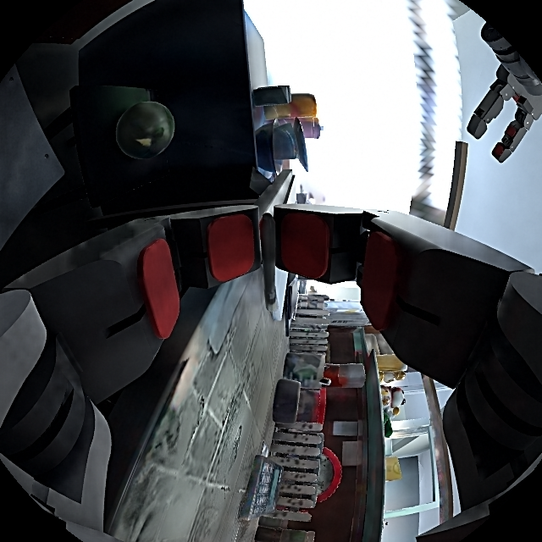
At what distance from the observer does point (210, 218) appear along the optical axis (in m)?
0.107

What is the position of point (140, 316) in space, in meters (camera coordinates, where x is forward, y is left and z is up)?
(0.062, 0.041, -0.014)

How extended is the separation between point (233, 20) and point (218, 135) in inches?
14.82

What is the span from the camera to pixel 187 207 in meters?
0.596

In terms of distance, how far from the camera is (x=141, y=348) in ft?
0.202

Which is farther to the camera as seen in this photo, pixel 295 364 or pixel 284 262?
pixel 295 364

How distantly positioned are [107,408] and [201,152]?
66.8 cm

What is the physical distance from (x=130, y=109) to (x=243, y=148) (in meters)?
0.331

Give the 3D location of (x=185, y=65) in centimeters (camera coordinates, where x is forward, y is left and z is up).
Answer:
(44.1, 25.3, 60.5)

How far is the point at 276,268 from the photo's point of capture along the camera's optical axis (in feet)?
0.927

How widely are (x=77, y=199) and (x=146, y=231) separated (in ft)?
1.823

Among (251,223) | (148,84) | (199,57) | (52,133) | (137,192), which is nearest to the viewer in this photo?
(251,223)

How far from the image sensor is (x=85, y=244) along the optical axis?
6.5 cm

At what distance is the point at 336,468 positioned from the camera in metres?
0.366

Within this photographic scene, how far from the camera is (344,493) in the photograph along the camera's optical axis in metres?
0.349

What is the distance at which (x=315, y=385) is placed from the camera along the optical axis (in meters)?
0.495

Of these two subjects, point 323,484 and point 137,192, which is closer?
point 323,484
